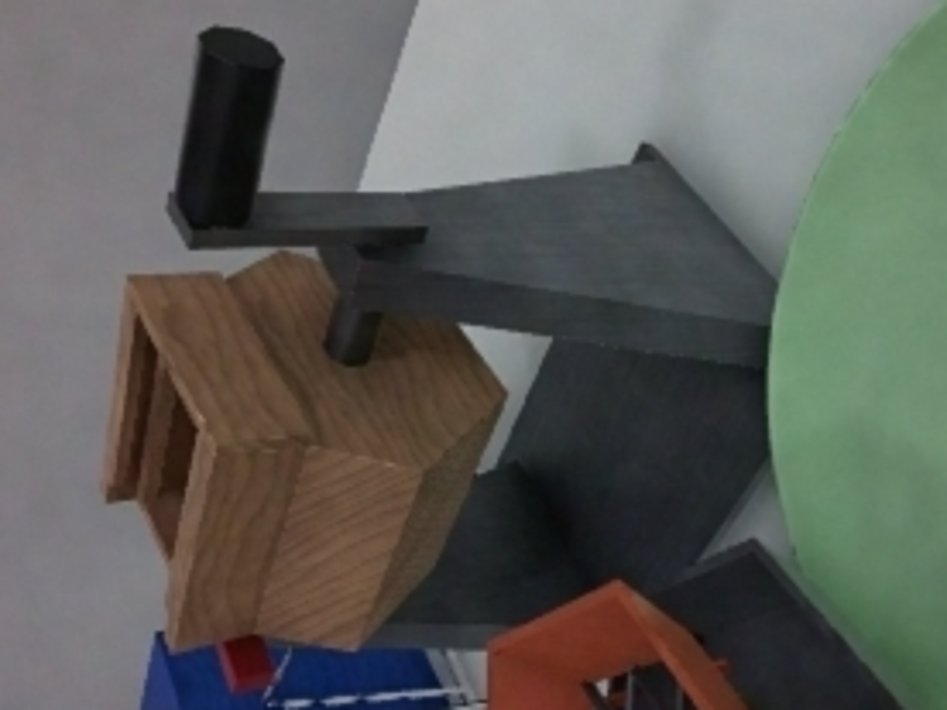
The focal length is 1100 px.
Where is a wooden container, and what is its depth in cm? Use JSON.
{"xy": [348, 519], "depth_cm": 26.8}
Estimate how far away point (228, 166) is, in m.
0.21
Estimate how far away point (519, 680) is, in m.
0.27
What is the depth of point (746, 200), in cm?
31.9
